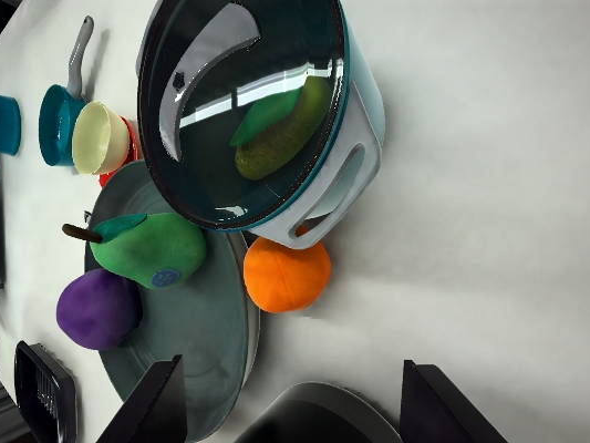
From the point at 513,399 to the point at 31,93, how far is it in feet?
2.52

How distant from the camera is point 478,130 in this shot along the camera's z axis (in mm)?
135

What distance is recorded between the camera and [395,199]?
0.15 m

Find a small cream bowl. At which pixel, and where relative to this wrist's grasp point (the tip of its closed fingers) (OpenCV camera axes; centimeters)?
(92, 131), offset (-24.1, -15.1, 22.3)

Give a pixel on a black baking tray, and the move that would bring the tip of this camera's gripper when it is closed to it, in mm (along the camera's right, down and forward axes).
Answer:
(39,389), offset (-530, 304, 429)

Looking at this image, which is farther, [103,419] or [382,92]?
[103,419]

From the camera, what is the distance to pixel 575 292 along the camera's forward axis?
122mm

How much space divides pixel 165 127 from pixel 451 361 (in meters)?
0.18

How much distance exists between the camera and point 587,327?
0.12m

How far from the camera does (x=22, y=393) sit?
488 millimetres

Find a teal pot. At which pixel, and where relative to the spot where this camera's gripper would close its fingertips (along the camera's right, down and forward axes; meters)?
(350,135), offset (0.018, -0.071, 0.016)

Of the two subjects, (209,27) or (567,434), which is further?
(567,434)

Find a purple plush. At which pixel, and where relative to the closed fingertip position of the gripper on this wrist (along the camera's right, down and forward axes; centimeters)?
(94, 299), offset (-19.7, 3.4, 17.3)

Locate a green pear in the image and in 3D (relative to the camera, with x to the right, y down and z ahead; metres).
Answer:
(145,248), at (-0.105, 0.019, 0.173)

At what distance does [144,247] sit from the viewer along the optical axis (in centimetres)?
17.2

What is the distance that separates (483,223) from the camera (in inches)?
5.35

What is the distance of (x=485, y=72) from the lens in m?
0.13

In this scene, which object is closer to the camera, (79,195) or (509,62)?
(509,62)

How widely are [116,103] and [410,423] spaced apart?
397 mm

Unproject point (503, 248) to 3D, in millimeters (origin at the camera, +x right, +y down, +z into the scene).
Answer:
(99, 13, 133)

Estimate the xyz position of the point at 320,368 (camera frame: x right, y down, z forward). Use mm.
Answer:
(17, 103, 183)

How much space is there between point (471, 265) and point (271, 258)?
103mm
